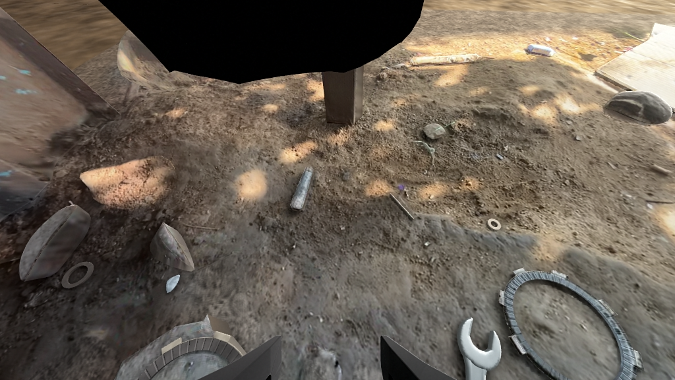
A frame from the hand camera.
The sideways correction needed to align the end effector with the grey pointed stone at 76,223 is 14.5 inches to the left.
Relative to where the gripper currently aims, the silver open end wrench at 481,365 lies 6.0 inches to the right and 4.1 inches down.
The grey flat stone slab at 132,363 lies ahead of the gripper tips, along the gripper axis, by 3.5 inches.
Expressed in the hand's own frame, the displacement to the tan speckled stone at 131,177 is 13.6 inches to the left, 4.1 inches up and 9.5 inches forward.
With the gripper as reference, the flat washer at 66,285 sits to the left.
